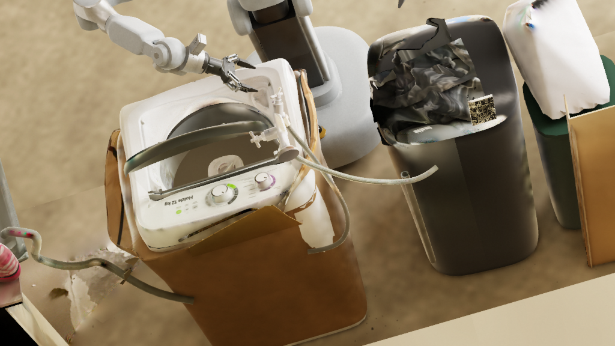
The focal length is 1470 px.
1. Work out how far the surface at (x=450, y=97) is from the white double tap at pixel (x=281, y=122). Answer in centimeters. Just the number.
60
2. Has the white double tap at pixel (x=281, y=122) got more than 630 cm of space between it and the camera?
no
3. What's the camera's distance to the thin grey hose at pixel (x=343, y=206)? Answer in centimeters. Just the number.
461
